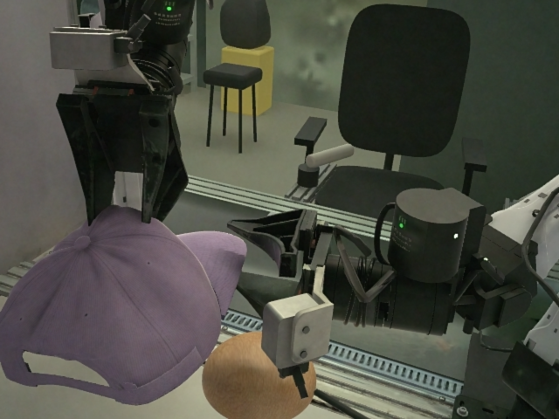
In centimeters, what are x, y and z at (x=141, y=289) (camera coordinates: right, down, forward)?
(-10.6, 6.1, 42.7)

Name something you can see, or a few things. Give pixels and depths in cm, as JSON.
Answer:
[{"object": "purple hat", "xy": [120, 320], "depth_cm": 40.5}]

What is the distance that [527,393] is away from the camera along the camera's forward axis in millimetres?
663

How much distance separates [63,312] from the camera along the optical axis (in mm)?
414

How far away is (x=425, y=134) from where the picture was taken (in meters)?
2.17

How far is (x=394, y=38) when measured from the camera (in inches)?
82.57

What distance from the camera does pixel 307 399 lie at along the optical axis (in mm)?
558

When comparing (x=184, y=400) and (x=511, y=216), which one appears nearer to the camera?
(x=511, y=216)

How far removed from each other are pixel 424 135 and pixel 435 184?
196mm

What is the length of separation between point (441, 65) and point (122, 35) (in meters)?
1.87

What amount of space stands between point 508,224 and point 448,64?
1.72 m

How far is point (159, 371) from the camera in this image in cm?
39.1

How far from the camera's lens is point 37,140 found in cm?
103.7

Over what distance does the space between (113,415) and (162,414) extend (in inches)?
2.63

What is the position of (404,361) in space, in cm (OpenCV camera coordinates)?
(20.1, 24.5, 89.3)

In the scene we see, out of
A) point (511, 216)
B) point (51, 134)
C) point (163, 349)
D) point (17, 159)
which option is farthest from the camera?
point (51, 134)

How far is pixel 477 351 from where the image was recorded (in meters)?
0.89
